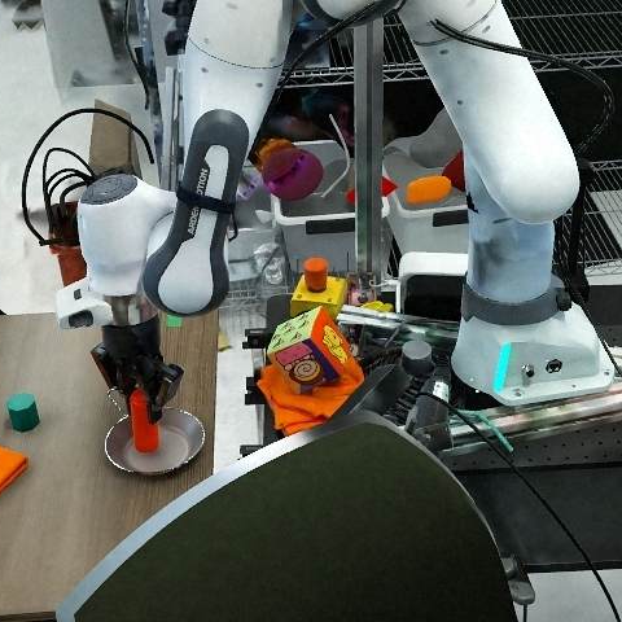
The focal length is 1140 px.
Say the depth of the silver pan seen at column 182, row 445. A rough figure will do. 1.6 m
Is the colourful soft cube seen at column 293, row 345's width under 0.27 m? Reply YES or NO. YES
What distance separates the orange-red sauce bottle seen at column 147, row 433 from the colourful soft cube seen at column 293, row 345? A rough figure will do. 0.2 m
